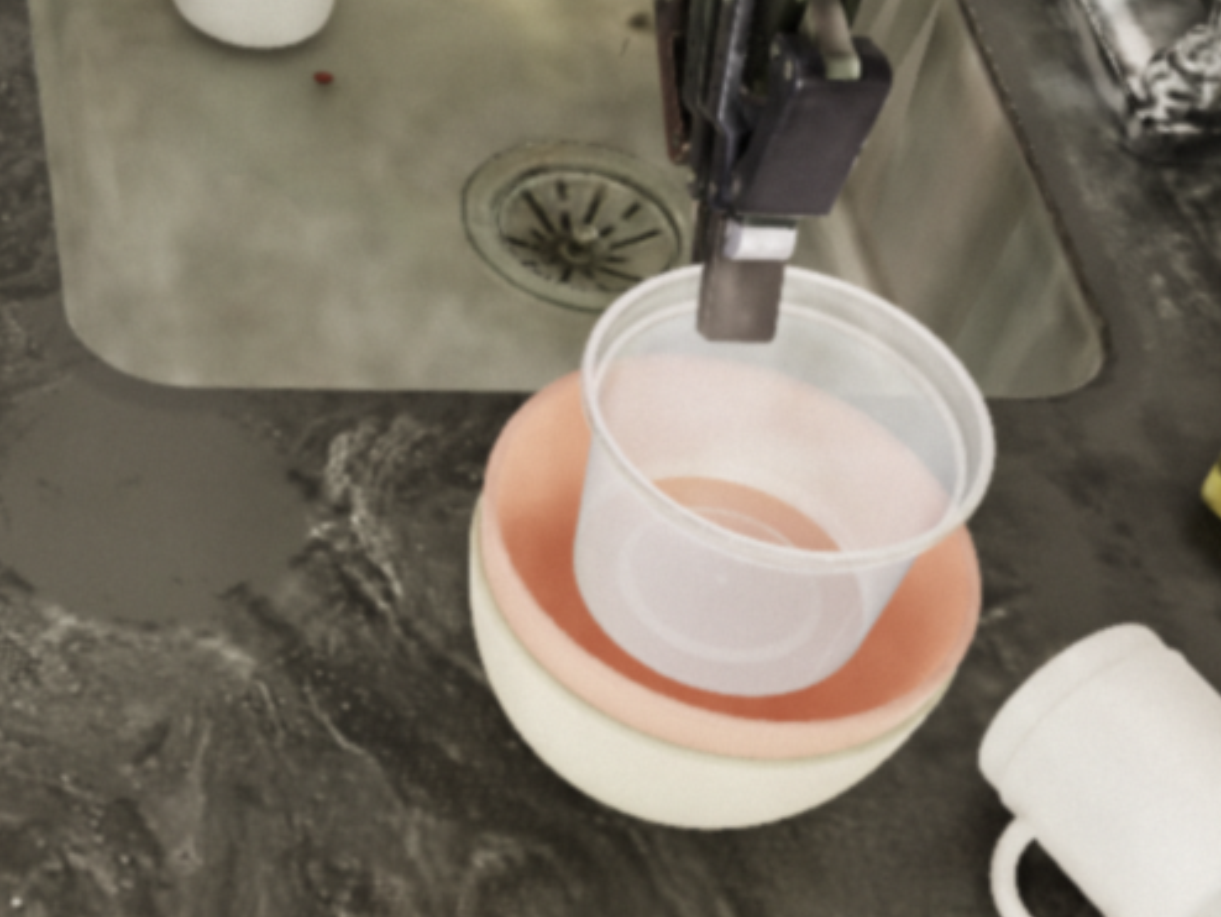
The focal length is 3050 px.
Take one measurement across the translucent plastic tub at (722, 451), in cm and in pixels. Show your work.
Physical size: about 11.0 cm
Edge pixels: (585, 476), (986, 488)
Size in the image = sqrt((986 - 585)^2 + (488 - 476)^2) = 401 px
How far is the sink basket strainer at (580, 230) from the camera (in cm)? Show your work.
Physical size: about 8.1 cm
Edge pixels: (499, 203), (672, 261)
Size in the image = sqrt((672 - 499)^2 + (261 - 203)^2) = 182 px
Distance = focal length * physical size / size in the image = 3050 * 8.1 / 182 = 135.7 cm
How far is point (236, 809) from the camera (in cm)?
92.5
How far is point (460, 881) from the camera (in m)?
0.917
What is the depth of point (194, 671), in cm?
95.9
